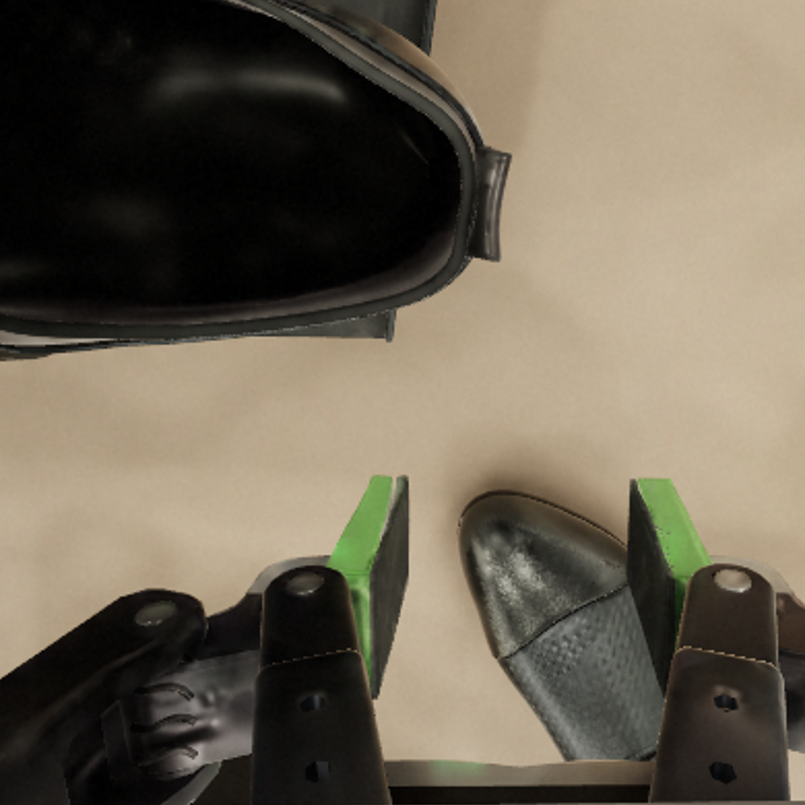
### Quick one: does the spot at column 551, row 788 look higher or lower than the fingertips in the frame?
lower

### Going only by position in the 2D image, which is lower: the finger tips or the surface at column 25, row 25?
the finger tips

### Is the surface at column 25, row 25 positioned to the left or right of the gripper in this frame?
left

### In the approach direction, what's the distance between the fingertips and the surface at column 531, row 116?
17.4 cm

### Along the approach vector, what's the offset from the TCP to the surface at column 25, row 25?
2.3 cm

